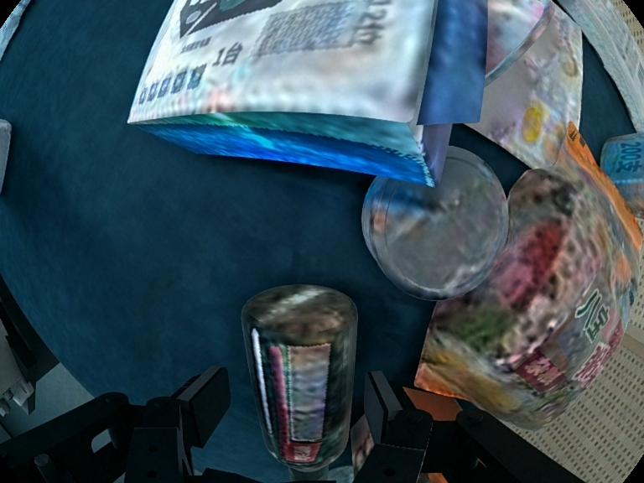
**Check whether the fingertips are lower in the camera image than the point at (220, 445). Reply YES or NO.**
NO.

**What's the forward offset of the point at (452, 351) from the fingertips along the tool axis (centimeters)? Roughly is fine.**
1 centimeter.

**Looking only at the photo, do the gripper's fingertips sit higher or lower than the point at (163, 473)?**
The gripper's fingertips are higher in the photo.

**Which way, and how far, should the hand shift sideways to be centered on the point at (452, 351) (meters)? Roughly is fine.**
Right 0.08 meters.

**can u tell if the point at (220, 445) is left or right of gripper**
Left.

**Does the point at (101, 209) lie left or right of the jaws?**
Left.

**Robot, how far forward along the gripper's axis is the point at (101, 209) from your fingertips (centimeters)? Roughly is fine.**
1 centimeter.

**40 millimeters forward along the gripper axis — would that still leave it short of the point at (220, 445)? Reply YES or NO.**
YES.

